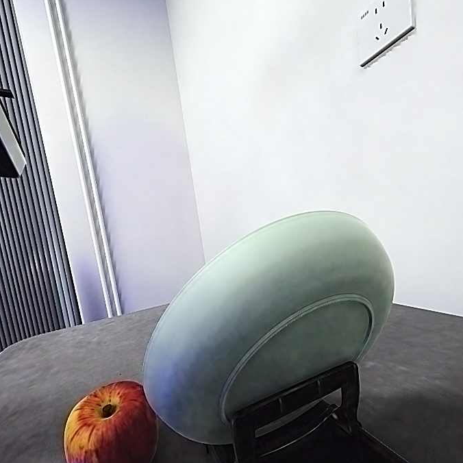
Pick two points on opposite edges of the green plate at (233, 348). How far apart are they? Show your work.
True size: about 15.7 cm
Edges: (145, 397), (384, 247)
Size in pixels = sqrt((384 - 145)^2 + (397 - 247)^2) = 282 px
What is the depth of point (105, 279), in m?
1.258
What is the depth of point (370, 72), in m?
0.428
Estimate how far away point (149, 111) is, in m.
1.295
